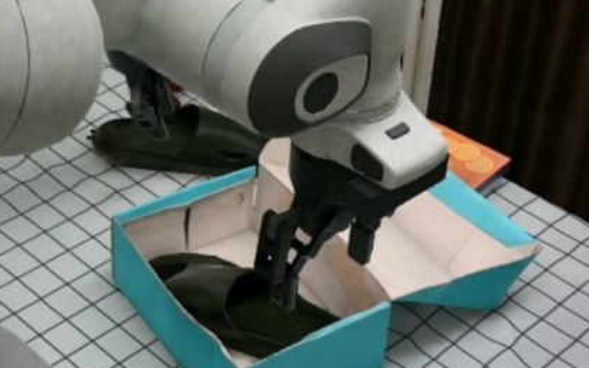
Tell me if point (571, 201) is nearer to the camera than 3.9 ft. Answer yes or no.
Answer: No
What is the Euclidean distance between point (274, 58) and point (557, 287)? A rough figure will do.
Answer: 3 ft
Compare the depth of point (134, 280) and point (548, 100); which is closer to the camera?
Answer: Point (134, 280)
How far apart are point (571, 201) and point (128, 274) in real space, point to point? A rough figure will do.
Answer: 3 ft
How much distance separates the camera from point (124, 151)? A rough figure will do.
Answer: 6 ft
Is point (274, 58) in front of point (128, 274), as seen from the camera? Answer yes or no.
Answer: Yes
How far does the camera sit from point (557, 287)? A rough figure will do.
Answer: 5 ft
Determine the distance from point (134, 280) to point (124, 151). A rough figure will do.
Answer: 1 ft
